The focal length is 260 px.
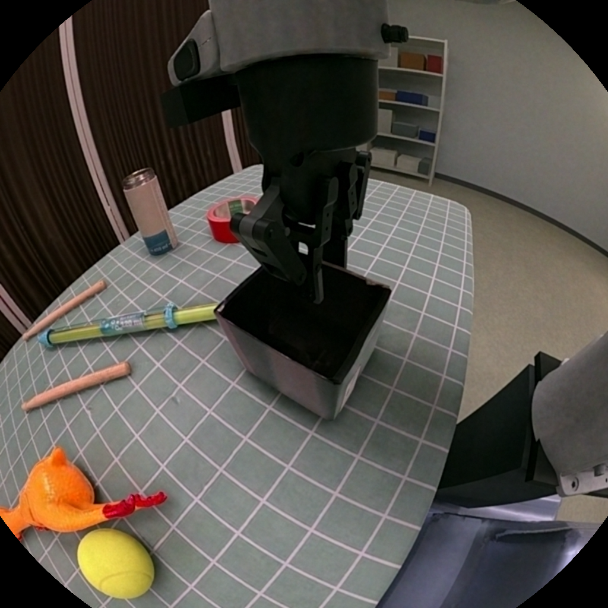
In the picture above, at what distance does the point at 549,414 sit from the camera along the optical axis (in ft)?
0.52

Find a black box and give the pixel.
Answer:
(275, 334)

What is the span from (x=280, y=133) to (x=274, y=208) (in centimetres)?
3.8

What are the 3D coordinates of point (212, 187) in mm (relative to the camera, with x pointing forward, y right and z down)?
(659, -267, -340)

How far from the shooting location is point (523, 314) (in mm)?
1182

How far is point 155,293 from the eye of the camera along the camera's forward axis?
1.152 ft

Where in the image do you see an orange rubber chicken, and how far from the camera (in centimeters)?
[120,510], 10.6 centimeters

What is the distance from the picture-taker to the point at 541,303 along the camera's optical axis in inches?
48.52

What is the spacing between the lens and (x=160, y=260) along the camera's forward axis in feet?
1.35

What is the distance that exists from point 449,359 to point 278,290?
0.683 feet

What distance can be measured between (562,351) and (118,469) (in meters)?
1.93

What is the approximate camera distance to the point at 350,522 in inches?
5.99

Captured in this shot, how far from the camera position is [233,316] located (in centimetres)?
21.0

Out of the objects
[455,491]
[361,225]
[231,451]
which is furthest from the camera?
[361,225]

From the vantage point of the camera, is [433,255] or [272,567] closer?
[272,567]

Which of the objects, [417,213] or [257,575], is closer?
[257,575]

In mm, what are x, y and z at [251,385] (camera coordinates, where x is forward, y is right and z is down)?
(247, -53, 83)

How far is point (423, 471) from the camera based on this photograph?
0.576 ft

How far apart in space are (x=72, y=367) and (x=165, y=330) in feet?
0.56
